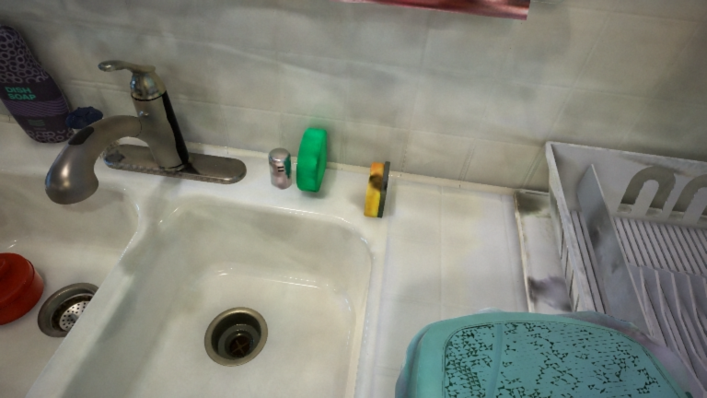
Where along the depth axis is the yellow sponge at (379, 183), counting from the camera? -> It's roughly 68 centimetres from the lens.
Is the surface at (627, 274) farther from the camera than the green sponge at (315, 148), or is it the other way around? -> The green sponge at (315, 148) lies farther out.
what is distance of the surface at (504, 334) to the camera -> The surface at (504, 334) sits about 34 centimetres away.
